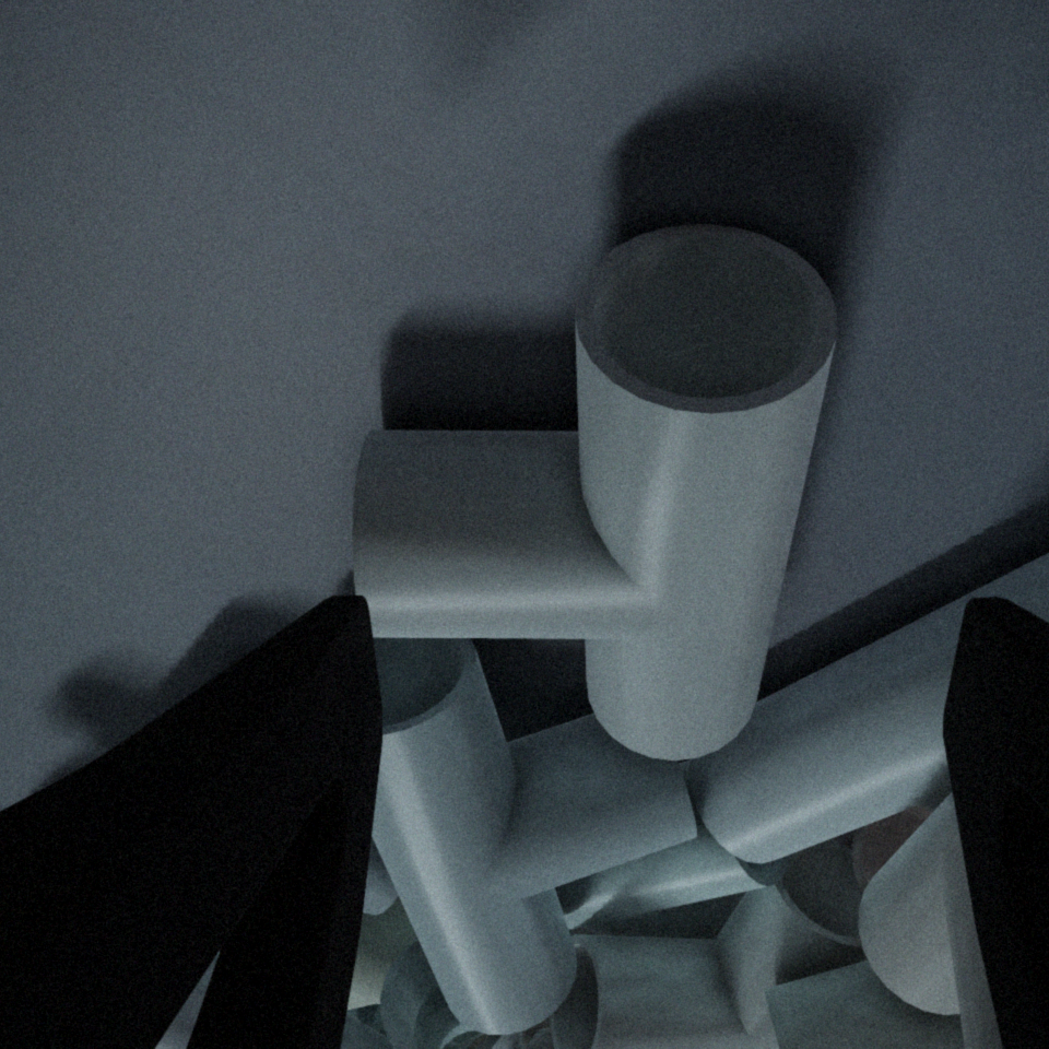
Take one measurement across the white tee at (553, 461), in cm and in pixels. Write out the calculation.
Physical span: about 4.5 cm
Endpoints: (411, 430), (797, 515)
Apparent span = sqrt((797 - 411)^2 + (515 - 430)^2) = 395 px
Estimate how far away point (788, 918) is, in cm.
20.7
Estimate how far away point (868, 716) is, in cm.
17.0
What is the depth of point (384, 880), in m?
0.213
